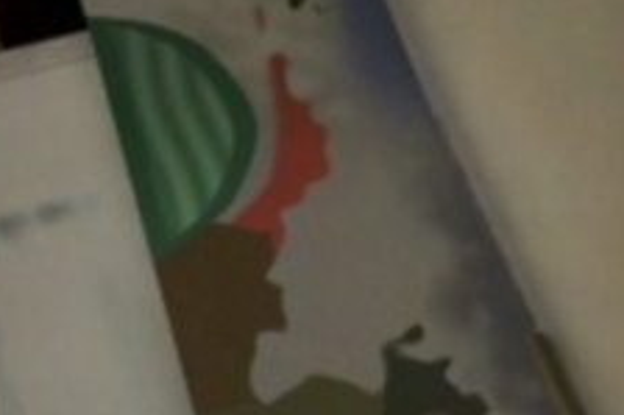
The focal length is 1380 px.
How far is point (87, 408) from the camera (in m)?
0.301
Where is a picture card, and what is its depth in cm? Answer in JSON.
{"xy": [204, 15], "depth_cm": 35.8}
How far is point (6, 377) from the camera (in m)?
0.303
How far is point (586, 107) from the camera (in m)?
0.261
